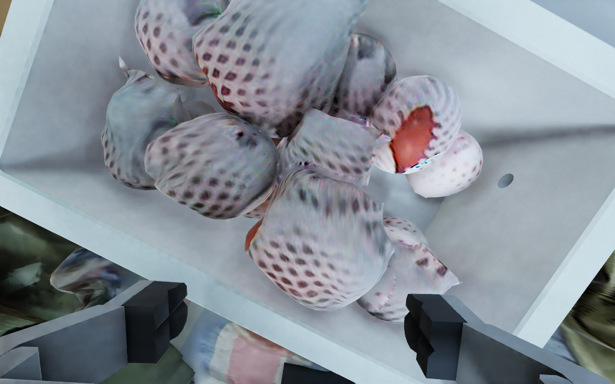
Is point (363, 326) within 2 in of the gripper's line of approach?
No.
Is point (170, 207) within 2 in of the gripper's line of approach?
No.
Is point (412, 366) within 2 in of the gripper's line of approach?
No.
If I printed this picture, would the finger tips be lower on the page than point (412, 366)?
No.
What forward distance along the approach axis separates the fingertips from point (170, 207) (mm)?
Around 103 mm forward.
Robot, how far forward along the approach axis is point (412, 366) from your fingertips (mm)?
Approx. 56 mm.
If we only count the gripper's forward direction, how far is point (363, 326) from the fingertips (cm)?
Still 7.3 cm.
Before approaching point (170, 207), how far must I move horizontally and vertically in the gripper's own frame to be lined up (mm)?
Shift 107 mm left and 16 mm up.
